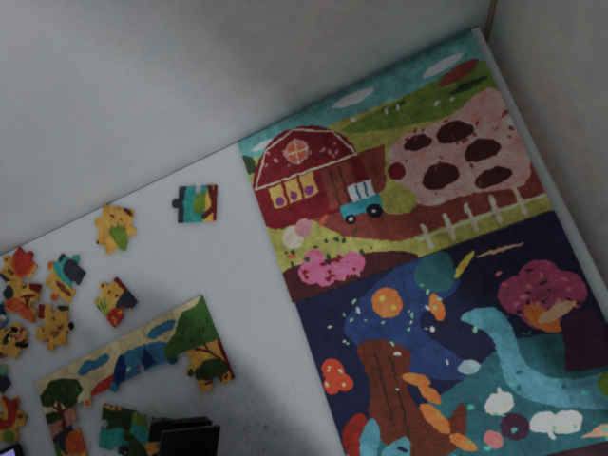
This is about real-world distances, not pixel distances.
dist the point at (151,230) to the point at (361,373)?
approx. 346mm
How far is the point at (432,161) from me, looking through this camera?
approx. 492mm
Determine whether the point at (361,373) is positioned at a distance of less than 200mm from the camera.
no
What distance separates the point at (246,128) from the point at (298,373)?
approx. 316mm
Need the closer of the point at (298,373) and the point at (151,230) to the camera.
the point at (298,373)
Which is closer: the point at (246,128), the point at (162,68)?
the point at (162,68)
